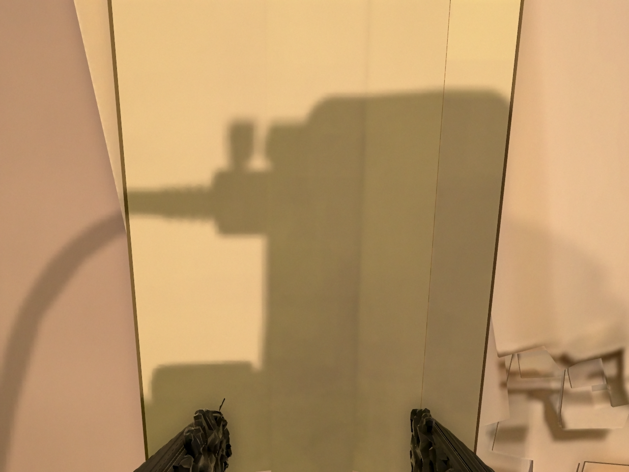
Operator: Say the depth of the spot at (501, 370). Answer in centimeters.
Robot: 12.5
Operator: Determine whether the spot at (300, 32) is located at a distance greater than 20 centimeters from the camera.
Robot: no
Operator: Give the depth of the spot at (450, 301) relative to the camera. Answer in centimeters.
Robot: 10.0
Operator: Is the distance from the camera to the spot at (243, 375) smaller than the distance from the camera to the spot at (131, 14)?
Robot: no
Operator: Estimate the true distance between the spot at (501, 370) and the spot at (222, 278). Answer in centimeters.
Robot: 8.0
